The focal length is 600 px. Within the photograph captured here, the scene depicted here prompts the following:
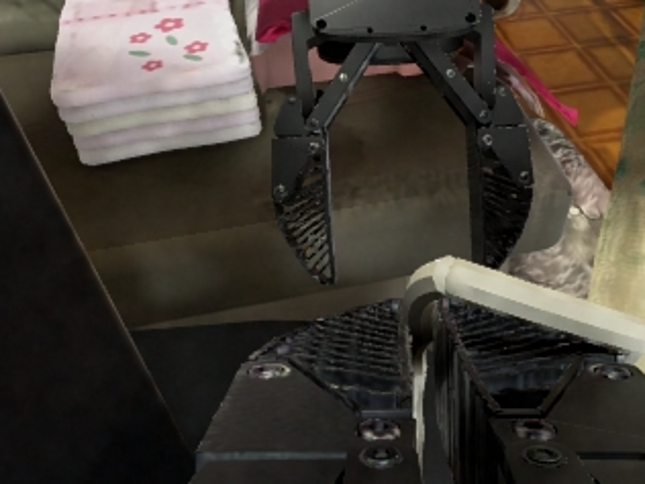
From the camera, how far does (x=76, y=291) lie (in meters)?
0.390

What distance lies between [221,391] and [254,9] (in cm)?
58.6

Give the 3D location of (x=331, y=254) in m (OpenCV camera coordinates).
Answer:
(0.006, 0.004, 0.279)

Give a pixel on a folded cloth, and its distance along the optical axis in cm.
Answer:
[194,123], 85.0 cm

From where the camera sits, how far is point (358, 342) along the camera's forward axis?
0.106 meters

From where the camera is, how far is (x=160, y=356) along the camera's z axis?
2.497 ft

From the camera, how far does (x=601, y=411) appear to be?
76mm

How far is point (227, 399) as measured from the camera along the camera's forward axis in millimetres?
84

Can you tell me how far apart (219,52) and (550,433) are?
0.821 metres

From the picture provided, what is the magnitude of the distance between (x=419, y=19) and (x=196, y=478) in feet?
0.778

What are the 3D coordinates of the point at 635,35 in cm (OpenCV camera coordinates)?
(96.4, -63.2, 166.1)

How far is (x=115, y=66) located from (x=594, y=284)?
0.758m

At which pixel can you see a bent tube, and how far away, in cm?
[501, 286], 8.5 cm

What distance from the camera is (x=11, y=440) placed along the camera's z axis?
0.379 meters

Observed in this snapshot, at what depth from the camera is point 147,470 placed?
542 millimetres

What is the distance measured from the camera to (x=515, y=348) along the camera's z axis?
0.325 ft
